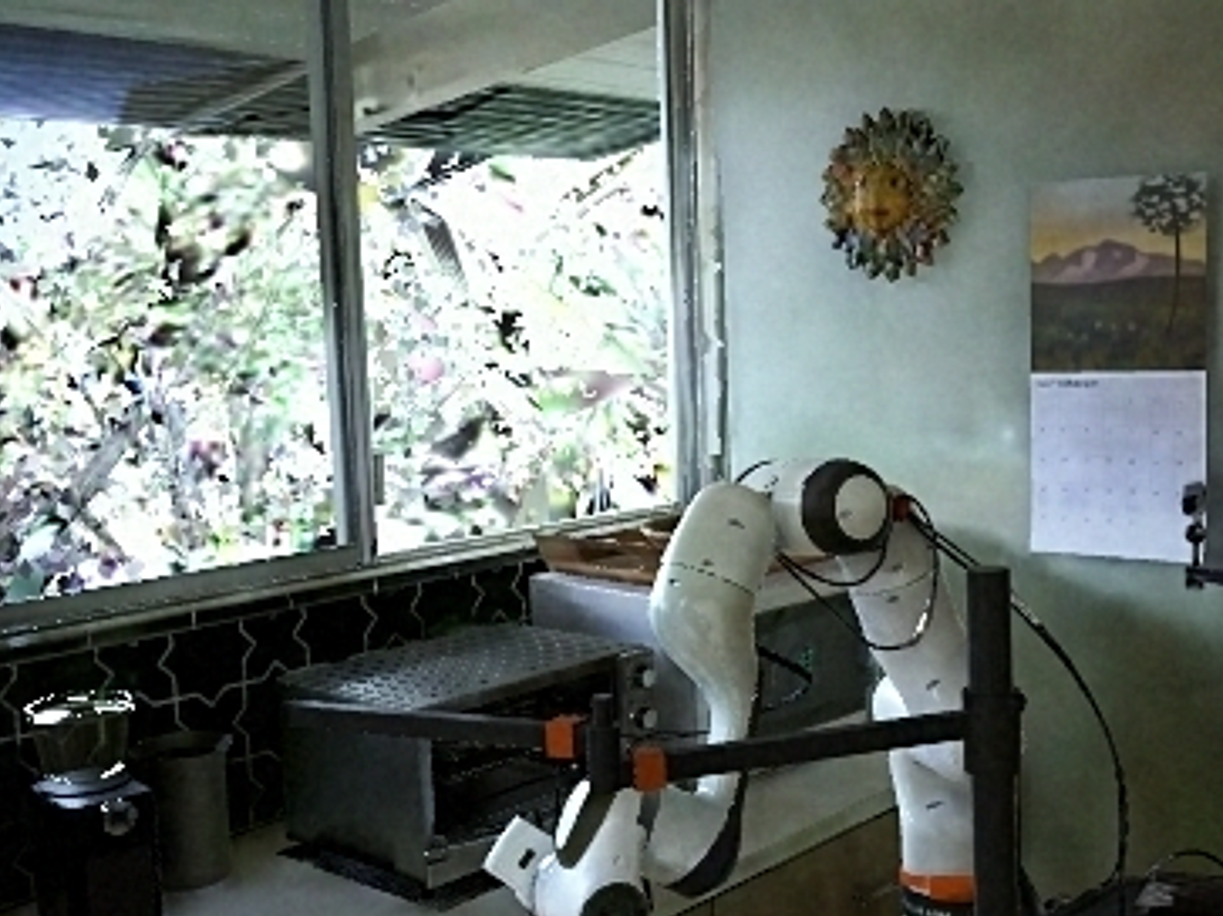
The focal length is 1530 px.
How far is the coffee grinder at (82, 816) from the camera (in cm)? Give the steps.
Actual span: about 15.5 cm
Edges: (30, 821), (154, 811)
Apparent span = sqrt((154 - 30)^2 + (821 - 811)^2) = 124 px
Distance from the camera = focal length * actual span / apparent span = 1530 * 15.5 / 124 = 191.2 cm
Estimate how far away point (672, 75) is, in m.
2.98
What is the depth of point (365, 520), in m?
2.40
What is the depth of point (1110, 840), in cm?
256.2
